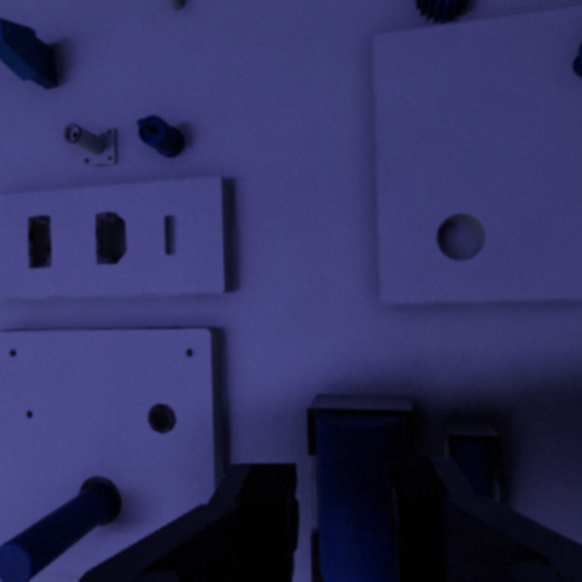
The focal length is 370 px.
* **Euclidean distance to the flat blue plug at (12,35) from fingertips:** 22.1 centimeters
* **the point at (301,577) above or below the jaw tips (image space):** below
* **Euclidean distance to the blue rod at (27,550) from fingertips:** 12.2 centimeters
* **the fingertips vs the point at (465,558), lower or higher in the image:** higher
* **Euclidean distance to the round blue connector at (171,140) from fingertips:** 15.4 centimeters
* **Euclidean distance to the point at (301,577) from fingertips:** 11.0 centimeters
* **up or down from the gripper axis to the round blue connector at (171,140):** up
